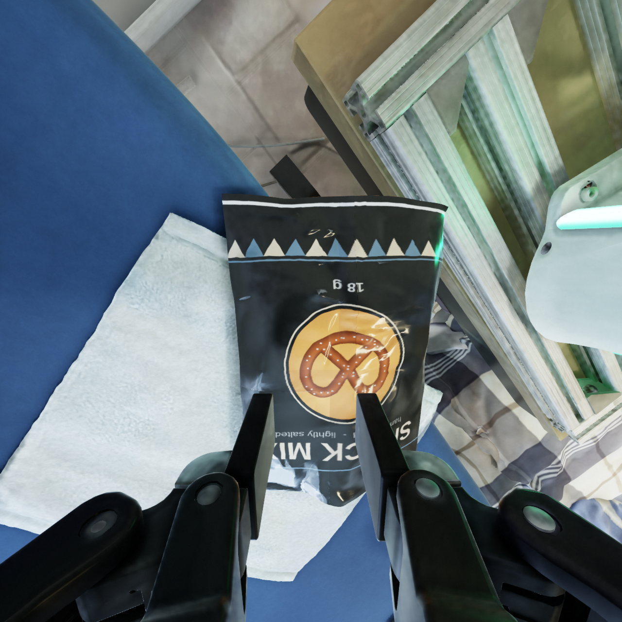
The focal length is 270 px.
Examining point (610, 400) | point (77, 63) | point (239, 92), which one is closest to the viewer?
point (77, 63)

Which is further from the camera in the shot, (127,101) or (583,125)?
(583,125)

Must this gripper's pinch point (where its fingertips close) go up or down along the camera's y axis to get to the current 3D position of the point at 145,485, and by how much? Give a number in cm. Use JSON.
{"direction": "down", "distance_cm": 7.6}

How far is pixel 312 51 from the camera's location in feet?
0.679

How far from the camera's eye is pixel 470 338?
0.424 metres

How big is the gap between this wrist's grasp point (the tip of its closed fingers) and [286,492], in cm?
14.6

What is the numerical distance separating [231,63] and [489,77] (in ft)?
3.093

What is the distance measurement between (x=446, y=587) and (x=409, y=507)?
0.51 inches

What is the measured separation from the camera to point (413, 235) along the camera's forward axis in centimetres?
14.6

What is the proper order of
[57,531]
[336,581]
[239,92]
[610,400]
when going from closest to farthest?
[57,531], [336,581], [610,400], [239,92]

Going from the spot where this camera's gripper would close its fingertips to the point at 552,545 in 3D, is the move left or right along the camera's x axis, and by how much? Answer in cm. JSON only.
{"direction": "right", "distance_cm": 3.9}

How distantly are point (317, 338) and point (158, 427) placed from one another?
11.7cm

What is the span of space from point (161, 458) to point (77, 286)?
117 millimetres

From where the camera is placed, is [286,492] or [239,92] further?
[239,92]

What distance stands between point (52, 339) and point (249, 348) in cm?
10.5

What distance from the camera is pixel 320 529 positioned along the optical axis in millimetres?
229

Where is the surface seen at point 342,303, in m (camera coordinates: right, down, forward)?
(0.016, -0.004, 0.139)

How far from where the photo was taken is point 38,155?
12.0 cm

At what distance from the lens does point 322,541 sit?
9.19 inches

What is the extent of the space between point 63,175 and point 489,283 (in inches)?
12.31

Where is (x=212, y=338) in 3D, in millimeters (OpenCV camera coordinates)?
(-58, 16, 158)

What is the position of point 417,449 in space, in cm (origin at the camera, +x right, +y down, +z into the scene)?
(9.2, 12.0, 23.2)

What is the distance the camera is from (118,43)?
0.118 meters

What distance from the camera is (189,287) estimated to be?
147mm

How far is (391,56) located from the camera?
184 mm

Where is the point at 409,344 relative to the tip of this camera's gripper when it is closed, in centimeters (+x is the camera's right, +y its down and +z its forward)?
(5.3, -2.1, 4.6)
